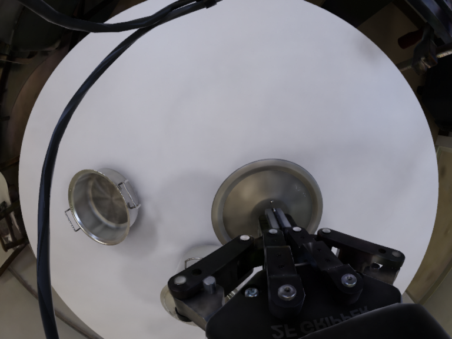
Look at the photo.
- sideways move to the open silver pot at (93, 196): Left: 231mm.
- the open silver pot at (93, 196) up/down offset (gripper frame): Down: 12mm.
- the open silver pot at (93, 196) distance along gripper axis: 66mm.
